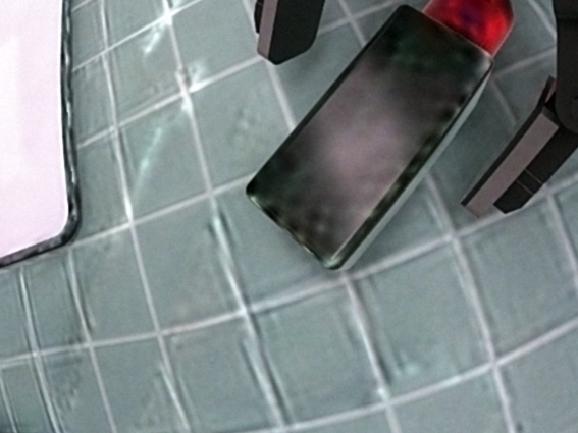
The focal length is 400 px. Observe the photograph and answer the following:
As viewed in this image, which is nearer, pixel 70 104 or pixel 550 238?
pixel 550 238

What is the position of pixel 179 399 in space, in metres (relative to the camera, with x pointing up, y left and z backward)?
(-0.074, 0.042, -0.145)

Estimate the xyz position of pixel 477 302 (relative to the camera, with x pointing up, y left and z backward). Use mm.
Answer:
(-31, -63, -124)

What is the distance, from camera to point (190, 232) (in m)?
0.152

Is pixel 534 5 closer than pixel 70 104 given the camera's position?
Yes

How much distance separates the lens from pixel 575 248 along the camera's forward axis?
0.381ft

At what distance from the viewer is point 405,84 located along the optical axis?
0.337ft

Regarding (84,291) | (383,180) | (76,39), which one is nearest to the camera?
(383,180)

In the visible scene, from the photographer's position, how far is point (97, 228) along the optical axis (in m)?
0.163

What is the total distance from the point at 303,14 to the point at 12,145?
6.85 inches

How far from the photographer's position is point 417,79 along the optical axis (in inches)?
4.01

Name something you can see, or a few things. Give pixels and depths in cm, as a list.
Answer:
- black rectangular container (322, 178): 10.5 cm
- whiteboard (10, 82): 19.0 cm

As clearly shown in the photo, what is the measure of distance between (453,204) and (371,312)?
1.80 inches

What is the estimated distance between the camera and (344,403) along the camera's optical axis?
5.12 inches

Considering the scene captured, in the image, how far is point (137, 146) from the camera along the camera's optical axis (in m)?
0.164

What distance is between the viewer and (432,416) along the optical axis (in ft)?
0.401

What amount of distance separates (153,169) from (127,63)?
0.059m

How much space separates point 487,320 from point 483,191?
0.182 feet
